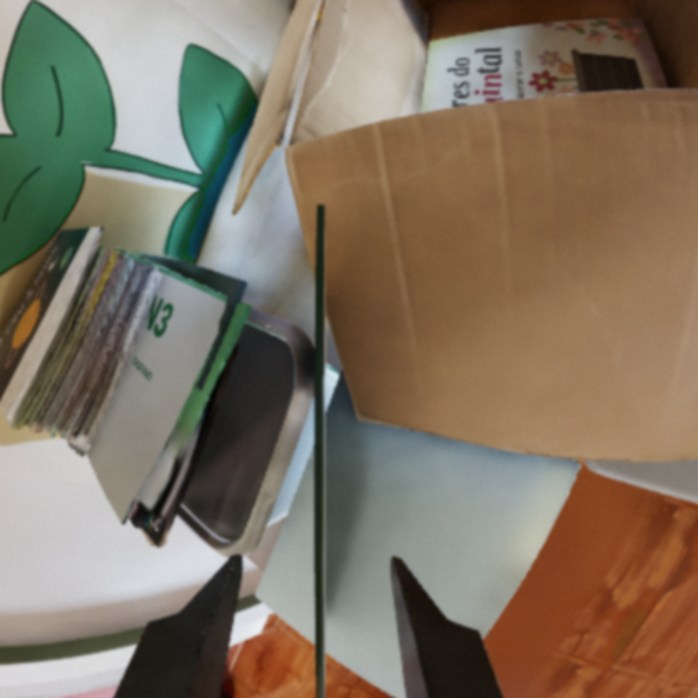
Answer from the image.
What's the z-distance of the brown cardboard box seen at (x=645, y=226) from the camera?
A) 12.7 cm B) 62.4 cm C) 36.7 cm D) 21.6 cm
Answer: A
So is the dark green books seen at (x=321, y=463) further from the camera than 6 cm, would you say?
A) Yes B) No
Answer: A
What's the distance from my viewpoint to the spot at pixel (x=456, y=333)?
A) 76.5 cm B) 32.4 cm C) 21.1 cm D) 49.8 cm
Answer: C
What is the distance between the camera and the spot at pixel (x=239, y=64)?
A) 16.0 cm B) 50.5 cm C) 28.4 cm
Answer: B
I want to know how far the spot at pixel (x=39, y=358) is from the camera.
A) 53.6 cm B) 38.3 cm C) 75.1 cm D) 27.3 cm
Answer: D
